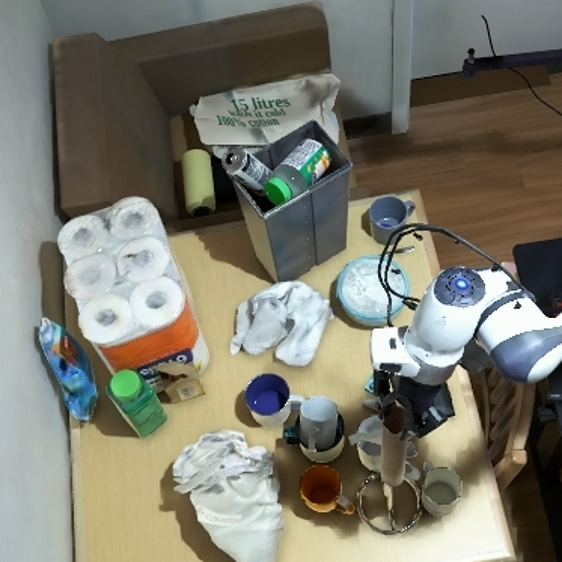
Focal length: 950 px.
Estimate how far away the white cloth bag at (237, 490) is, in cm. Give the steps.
Real span ≈ 26.8 cm
Edges: (199, 438), (278, 544)
Span in pixels = √((278 − 199)² + (544 − 438)²) = 132 px
Depth = focal length × real span ÷ span in pixels = 950 × 26.8 ÷ 132 = 192.9 cm
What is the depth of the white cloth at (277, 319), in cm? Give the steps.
Real span ≈ 20.1 cm
Edges: (238, 312), (324, 328)
Span in pixels = √((324 − 238)² + (328 − 312)²) = 87 px
Depth = focal length × real span ÷ span in pixels = 950 × 20.1 ÷ 87 = 219.5 cm
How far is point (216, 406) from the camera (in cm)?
210.5
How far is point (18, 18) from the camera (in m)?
2.35
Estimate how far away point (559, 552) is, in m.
2.52
